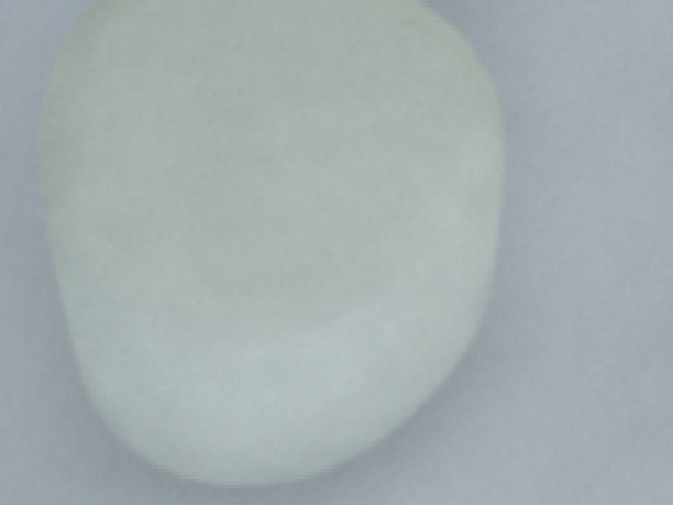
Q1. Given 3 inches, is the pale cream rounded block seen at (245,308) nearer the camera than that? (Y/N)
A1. N

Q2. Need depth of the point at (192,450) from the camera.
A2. Around 6.3 inches

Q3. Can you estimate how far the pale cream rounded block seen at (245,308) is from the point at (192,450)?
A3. Around 0.8 inches

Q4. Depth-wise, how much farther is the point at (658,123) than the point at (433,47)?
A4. Around 1.1 inches

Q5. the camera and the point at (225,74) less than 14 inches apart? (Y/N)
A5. Y

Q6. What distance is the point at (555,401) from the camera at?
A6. Around 6.8 inches

